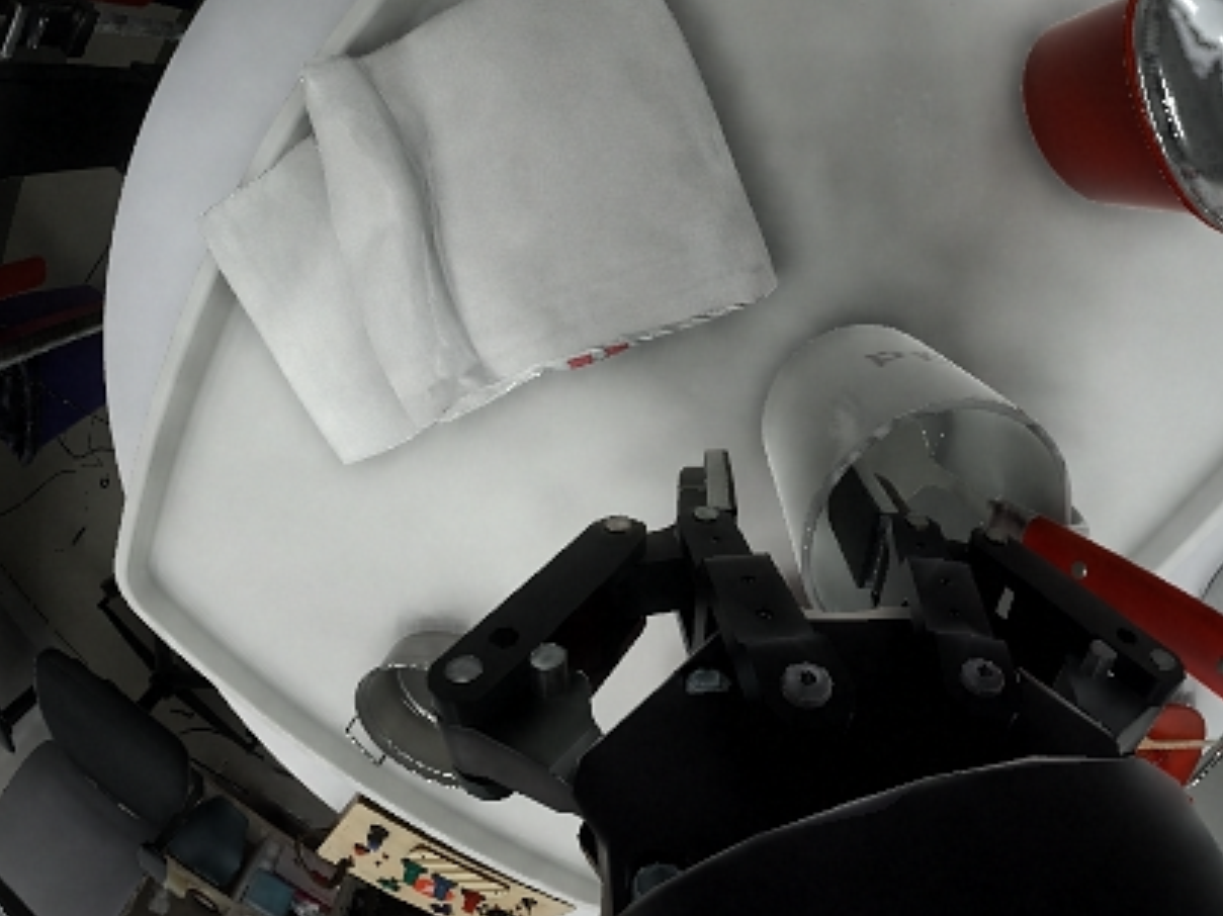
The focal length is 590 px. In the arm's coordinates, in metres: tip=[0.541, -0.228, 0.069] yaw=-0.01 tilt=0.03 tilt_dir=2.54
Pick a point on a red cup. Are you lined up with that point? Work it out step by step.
Red cup: pixel (1066, 68)
Going straight down, the gripper lands at: (755, 407)
Offset right in the picture ~ 0.097 m
Offset up in the picture ~ 0.147 m
Picture right, in the arm's axes = (cos(yaw), sin(yaw)) = (cos(-0.01), sin(-0.01)) = (1.000, -0.010)
Picture up, in the arm's axes = (-sin(yaw), cos(yaw)) = (0.010, 1.000)
Move = offset right * picture right + offset up * picture up = 0.097 * (1.000, -0.010) + 0.147 * (0.010, 1.000) = (0.098, 0.146) m
Goal = tip + move = (0.541, -0.228) + (0.098, 0.146) = (0.639, -0.082) m
Length of the move = sqrt(0.098**2 + 0.146**2) = 0.176 m
Lined up (within 0.02 m)? 0.176 >= 0.02, so no
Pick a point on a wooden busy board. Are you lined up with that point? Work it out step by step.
Wooden busy board: pixel (383, 832)
Going straight down, the gripper lands at: (755, 407)
Offset right in the picture ~ -0.234 m
Offset up in the picture ~ -0.317 m
Picture right, in the arm's axes = (cos(yaw), sin(yaw)) = (cos(-0.01), sin(-0.01)) = (1.000, -0.010)
Picture up, in the arm's axes = (-sin(yaw), cos(yaw)) = (0.010, 1.000)
Move = offset right * picture right + offset up * picture up = -0.234 * (1.000, -0.010) + (-0.317) * (0.010, 1.000) = (-0.237, -0.315) m
Goal = tip + move = (0.541, -0.228) + (-0.237, -0.315) = (0.304, -0.543) m
Length of the move = sqrt((-0.237)**2 + (-0.315)**2) = 0.394 m
Lined up (within 0.02 m)? 0.394 >= 0.02, so no
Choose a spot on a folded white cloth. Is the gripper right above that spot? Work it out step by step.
Folded white cloth: pixel (569, 147)
Going straight down, the gripper lands at: (755, 407)
Offset right in the picture ~ -0.070 m
Offset up in the picture ~ 0.097 m
Picture right, in the arm's axes = (cos(yaw), sin(yaw)) = (cos(-0.01), sin(-0.01)) = (1.000, -0.010)
Picture up, in the arm's axes = (-sin(yaw), cos(yaw)) = (0.010, 1.000)
Move = offset right * picture right + offset up * picture up = -0.070 * (1.000, -0.010) + 0.097 * (0.010, 1.000) = (-0.069, 0.098) m
Goal = tip + move = (0.541, -0.228) + (-0.069, 0.098) = (0.472, -0.130) m
Length of the move = sqrt((-0.069)**2 + 0.098**2) = 0.120 m
Lined up (within 0.02 m)? 0.120 >= 0.02, so no
